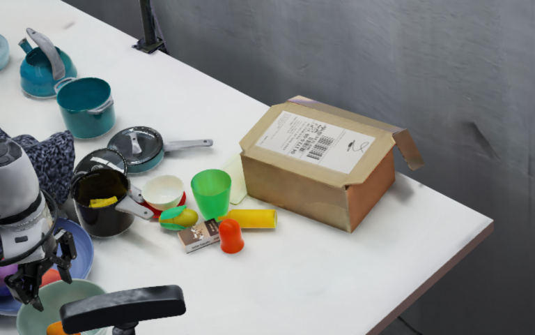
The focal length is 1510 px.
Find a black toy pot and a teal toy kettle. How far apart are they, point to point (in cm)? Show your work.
Black toy pot: pixel (95, 225), depth ≈ 284.2 cm
Teal toy kettle: pixel (39, 81), depth ≈ 319.0 cm
Difference across the image ≈ 33.1 cm
Depth difference = 319.0 - 284.2 = 34.8 cm
Straight-line distance = √(difference across the image² + depth difference²) = √(33.1² + 34.8²) = 48.0 cm
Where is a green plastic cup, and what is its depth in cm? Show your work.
Pixel: (207, 188)
Edges: (193, 195), (230, 195)
Apparent size = 230 - 193 = 37 px
Physical size ≈ 6.9 cm
Depth = focal length × physical size / apparent size = 1510 × 6.9 / 37 = 281.6 cm
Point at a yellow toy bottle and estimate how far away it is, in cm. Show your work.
Pixel: (244, 218)
Edges: (218, 218), (277, 218)
Apparent size = 277 - 218 = 59 px
Physical size ≈ 11.2 cm
Depth = focal length × physical size / apparent size = 1510 × 11.2 / 59 = 286.6 cm
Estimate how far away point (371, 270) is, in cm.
272.1
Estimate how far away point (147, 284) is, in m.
2.76
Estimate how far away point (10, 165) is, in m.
2.36
